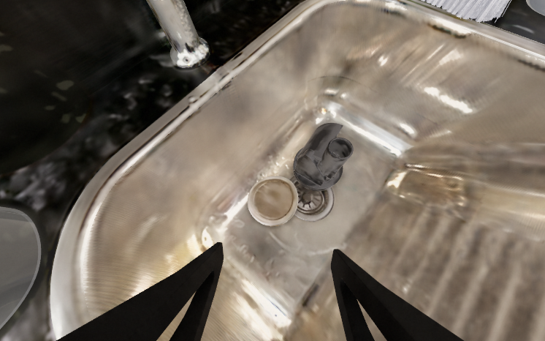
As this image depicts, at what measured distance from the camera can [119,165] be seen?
141 millimetres

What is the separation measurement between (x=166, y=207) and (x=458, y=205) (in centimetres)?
40.3

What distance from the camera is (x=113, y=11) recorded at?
14.8cm

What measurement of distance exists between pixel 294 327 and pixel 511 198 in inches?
13.45

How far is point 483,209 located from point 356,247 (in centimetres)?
17.2

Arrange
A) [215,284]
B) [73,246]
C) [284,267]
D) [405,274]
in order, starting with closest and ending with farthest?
1. [215,284]
2. [73,246]
3. [405,274]
4. [284,267]

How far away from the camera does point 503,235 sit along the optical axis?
0.201 m

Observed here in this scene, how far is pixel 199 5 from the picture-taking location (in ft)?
0.641

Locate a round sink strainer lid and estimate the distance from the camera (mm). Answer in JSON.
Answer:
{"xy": [266, 197], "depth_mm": 324}

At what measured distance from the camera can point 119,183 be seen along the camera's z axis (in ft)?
0.471

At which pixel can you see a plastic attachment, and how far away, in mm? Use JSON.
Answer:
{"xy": [327, 155], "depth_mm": 223}

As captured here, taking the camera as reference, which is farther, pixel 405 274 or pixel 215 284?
pixel 405 274

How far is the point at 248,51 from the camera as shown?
0.183 metres

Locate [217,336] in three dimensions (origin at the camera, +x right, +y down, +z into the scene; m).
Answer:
(-0.057, 0.170, 0.170)

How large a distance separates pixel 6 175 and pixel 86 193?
8.1cm

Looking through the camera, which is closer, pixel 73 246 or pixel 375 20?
pixel 73 246

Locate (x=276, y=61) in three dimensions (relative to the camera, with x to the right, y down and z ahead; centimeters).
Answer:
(0.5, -14.0, 21.6)

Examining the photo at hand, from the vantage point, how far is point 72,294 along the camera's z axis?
0.110 meters

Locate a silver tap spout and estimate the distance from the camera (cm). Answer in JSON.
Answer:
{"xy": [174, 14], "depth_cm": 14.3}

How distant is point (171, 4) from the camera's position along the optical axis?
0.452ft
